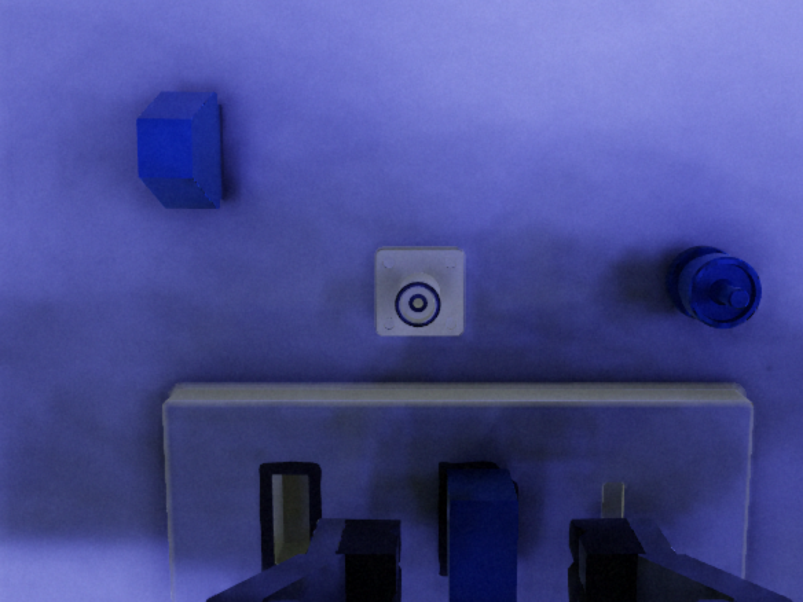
For the small blue stepped cylinder, what's the left/right correction for the gripper? Answer: 41mm right
distance from fingertips to the point at <553, 598>? Answer: 26mm
How far forward until the jaws are level with the small blue stepped cylinder? Answer: 10mm
Does the TCP fall short of the point at <52, 151> after 10mm along its heading? Answer: yes
